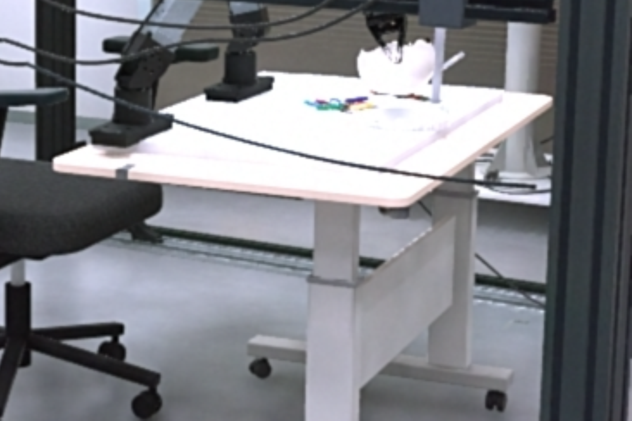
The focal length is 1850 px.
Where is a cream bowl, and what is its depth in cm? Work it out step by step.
Location: (384, 83)
Edges: (359, 74), (434, 63)
Size in the image = sqrt((434 - 359)^2 + (74 - 63)^2) = 76 px
Physical size ≈ 13.0 cm
Distance = focal length * physical size / size in the image = 1850 * 13.0 / 76 = 316.4 cm
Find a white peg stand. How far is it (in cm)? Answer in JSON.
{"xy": [417, 119], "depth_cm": 318.2}
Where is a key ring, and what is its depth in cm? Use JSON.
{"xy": [335, 102], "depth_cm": 340.1}
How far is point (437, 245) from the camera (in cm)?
349.2
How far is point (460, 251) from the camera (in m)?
3.60
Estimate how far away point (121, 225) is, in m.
3.52
